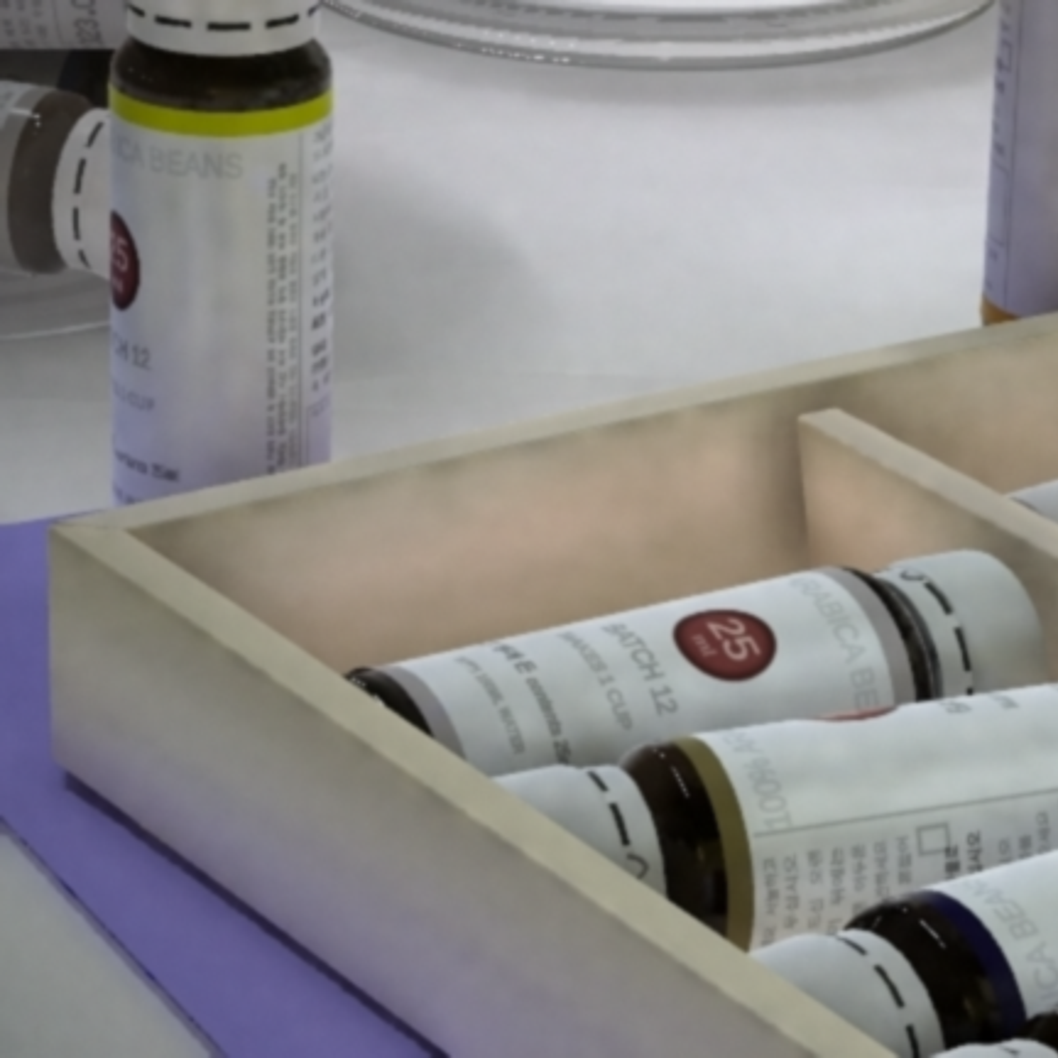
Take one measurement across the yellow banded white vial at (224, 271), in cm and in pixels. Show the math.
Physical span ≈ 2.4 cm
Edge pixels: (110, 271), (332, 271)
Span in the image = 332 − 110 = 222 px
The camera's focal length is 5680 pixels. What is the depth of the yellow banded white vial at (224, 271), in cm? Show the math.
Distance from the camera = focal length × physical span ÷ span in the image = 5680 × 2.4 ÷ 222 = 61.4 cm
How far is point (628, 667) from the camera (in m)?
0.558
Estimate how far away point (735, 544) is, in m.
0.624
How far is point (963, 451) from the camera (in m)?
0.641
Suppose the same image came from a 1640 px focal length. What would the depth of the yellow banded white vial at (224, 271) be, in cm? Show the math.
Distance from the camera = focal length × physical span ÷ span in the image = 1640 × 2.4 ÷ 222 = 17.7 cm
